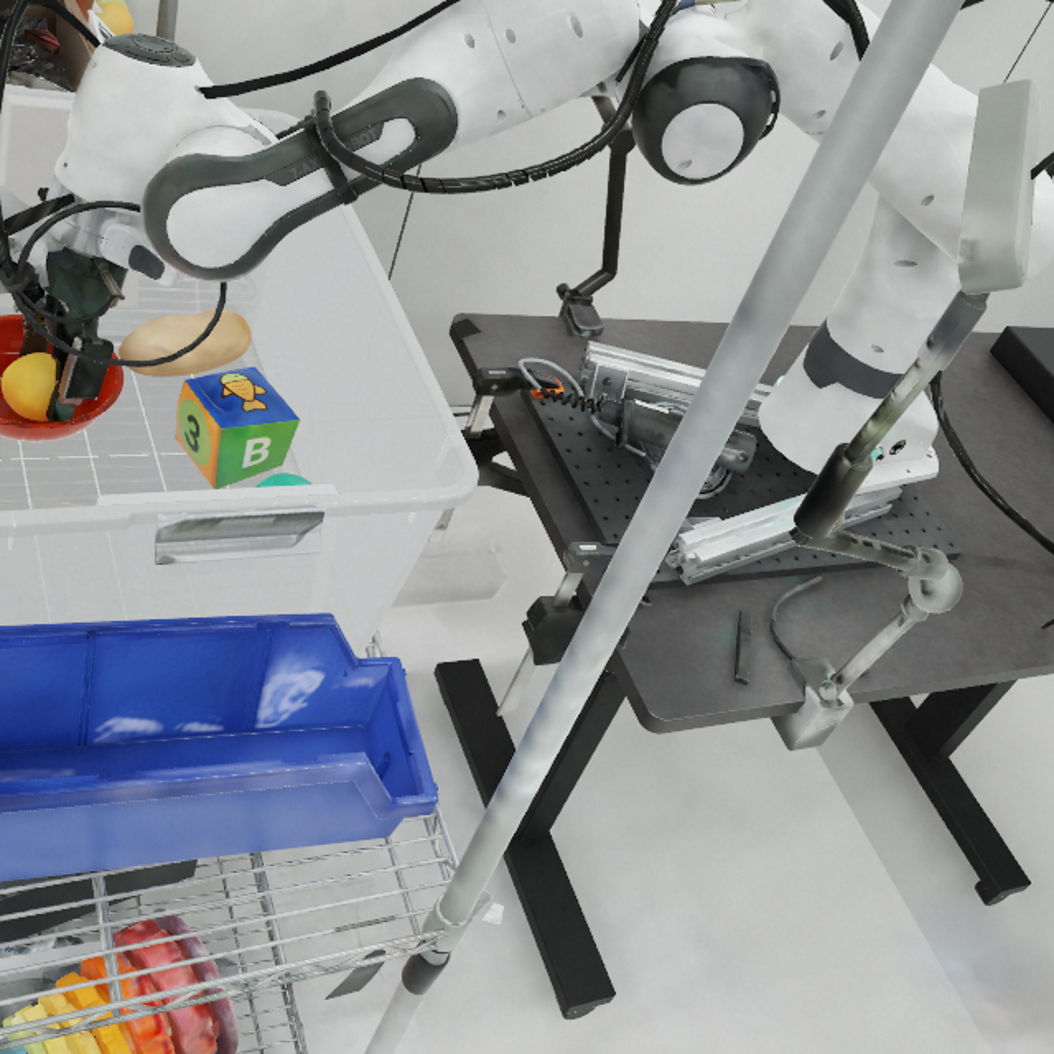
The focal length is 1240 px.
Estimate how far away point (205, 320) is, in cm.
127.7
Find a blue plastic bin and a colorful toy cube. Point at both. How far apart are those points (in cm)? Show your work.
Blue plastic bin: at (40, 705), depth: about 91.7 cm
Colorful toy cube: at (223, 424), depth: about 113.9 cm
Difference across the image: about 23.8 cm
Depth difference = 113.9 - 91.7 = 22.2 cm
Distance = sqrt(difference across the image^2 + depth difference^2) = sqrt(23.8^2 + 22.2^2) = 32.5 cm
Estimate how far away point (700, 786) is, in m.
2.068
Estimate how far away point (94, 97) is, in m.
0.982
